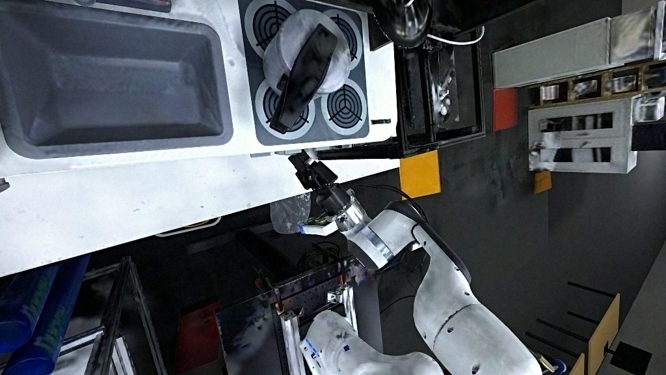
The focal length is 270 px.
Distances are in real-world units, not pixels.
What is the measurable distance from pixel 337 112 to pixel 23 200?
2.675 ft

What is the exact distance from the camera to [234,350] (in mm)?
803

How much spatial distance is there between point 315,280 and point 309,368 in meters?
0.268

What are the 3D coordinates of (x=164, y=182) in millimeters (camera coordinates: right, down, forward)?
(-524, -15, 846)

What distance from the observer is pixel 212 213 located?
931 mm

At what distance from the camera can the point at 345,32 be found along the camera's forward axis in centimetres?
55.8

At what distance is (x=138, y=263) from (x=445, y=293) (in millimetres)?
1688

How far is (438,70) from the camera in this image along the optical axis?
842 millimetres

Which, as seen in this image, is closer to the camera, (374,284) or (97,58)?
(97,58)

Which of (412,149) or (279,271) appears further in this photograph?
(279,271)

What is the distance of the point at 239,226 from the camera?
1.814 m

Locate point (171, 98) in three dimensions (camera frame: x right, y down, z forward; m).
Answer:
(-0.263, -0.145, 0.444)

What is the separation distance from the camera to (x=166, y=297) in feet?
5.285

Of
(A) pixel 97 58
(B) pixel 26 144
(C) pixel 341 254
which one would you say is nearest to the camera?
(B) pixel 26 144

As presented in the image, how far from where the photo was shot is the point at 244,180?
0.982 meters

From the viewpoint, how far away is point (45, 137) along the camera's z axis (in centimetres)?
34.7

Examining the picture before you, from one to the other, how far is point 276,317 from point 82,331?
129.8cm
